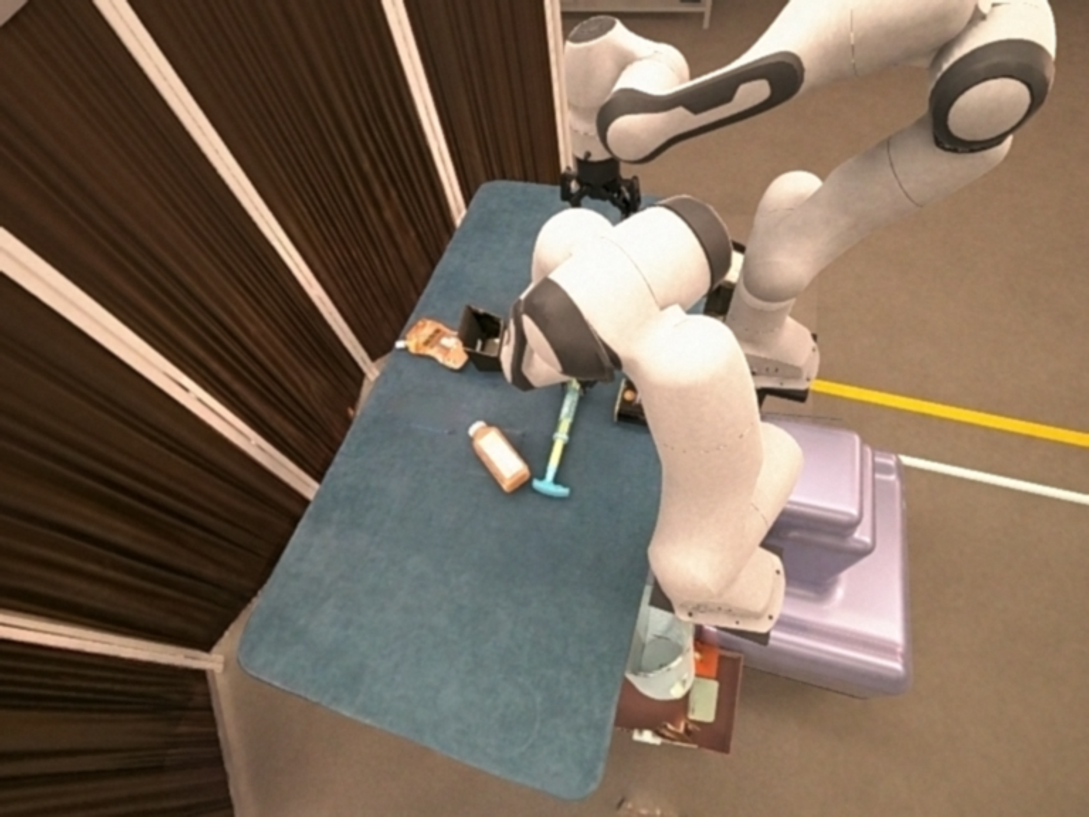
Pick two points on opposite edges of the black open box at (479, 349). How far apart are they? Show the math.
Real size ≈ 13.5 cm
Endpoints: (477, 370), (485, 312)
Size in pixels = √((485 − 477)² + (370 − 312)²) = 59 px
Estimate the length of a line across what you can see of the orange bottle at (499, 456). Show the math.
Real size ≈ 14.6 cm
Endpoints: (478, 429), (520, 483)
Size in pixels = √((520 − 478)² + (483 − 429)²) = 68 px
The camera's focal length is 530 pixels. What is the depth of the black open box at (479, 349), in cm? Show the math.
Distance = focal length × real size ÷ size in pixels = 530 × 13.5 ÷ 59 = 121.3 cm
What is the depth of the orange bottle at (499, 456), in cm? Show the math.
Distance = focal length × real size ÷ size in pixels = 530 × 14.6 ÷ 68 = 113.8 cm
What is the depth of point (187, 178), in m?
1.255
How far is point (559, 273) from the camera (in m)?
0.496
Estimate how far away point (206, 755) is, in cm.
145.2
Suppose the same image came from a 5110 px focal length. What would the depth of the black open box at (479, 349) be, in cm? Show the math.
Distance = focal length × real size ÷ size in pixels = 5110 × 13.5 ÷ 59 = 1169.2 cm
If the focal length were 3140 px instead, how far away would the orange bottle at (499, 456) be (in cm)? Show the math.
Distance = focal length × real size ÷ size in pixels = 3140 × 14.6 ÷ 68 = 674.2 cm
